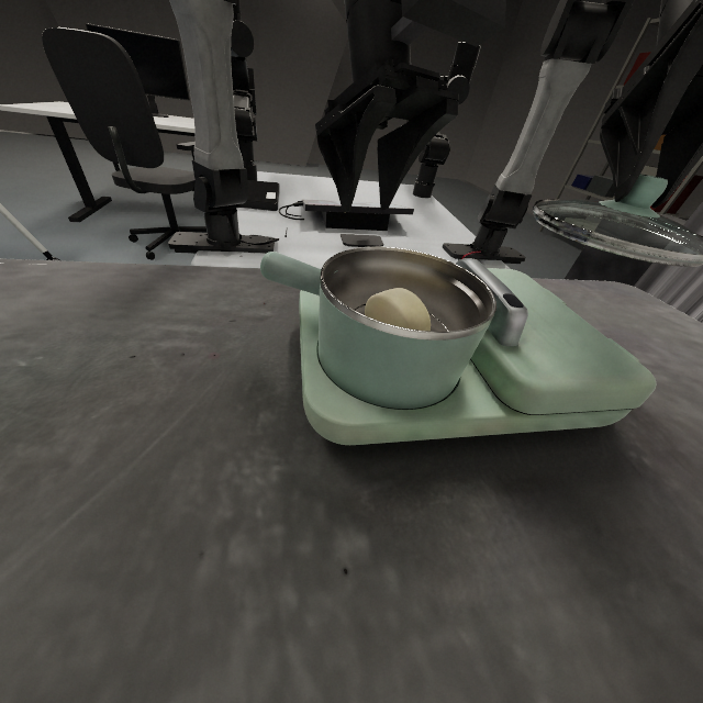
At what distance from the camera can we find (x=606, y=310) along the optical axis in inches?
23.34

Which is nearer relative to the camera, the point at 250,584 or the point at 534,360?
the point at 250,584

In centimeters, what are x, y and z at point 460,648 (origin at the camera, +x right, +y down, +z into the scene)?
(7.0, 19.1, 18.9)

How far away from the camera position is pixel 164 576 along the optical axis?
0.20m

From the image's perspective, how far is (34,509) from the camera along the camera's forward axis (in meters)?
0.22

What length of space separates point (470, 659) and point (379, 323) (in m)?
0.22

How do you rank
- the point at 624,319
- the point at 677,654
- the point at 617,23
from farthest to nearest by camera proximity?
the point at 624,319, the point at 617,23, the point at 677,654

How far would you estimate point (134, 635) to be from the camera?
0.18 m

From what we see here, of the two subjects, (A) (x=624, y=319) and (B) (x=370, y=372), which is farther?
(A) (x=624, y=319)

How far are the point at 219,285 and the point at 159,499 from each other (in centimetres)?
35.2

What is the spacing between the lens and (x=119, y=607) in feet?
0.61

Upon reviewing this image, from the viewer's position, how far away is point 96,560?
0.20 meters

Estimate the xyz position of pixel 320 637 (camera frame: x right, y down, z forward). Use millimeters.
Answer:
(-20, 180, 185)

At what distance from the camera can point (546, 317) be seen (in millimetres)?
352

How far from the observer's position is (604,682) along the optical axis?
0.18m

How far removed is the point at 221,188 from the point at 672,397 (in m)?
0.76

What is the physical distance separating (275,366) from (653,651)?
0.39m
